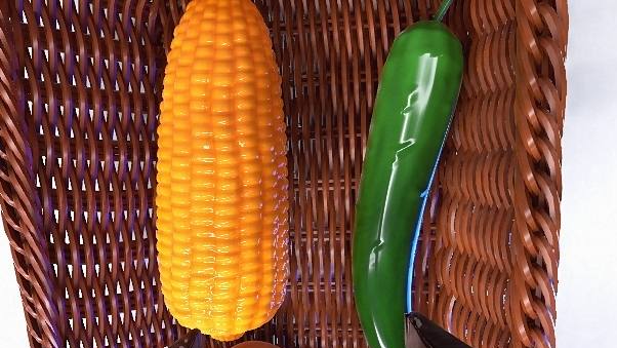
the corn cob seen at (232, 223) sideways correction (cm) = 2.5 to the left
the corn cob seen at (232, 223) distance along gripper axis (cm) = 6.8
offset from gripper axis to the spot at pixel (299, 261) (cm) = 0.2 to the left, then 2.7 down
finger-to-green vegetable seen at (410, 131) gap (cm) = 9.0
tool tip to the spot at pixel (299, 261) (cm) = 10.9
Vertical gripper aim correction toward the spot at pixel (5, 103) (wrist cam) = up
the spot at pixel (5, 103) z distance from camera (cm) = 19.2
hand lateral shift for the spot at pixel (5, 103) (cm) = 10.4 to the left
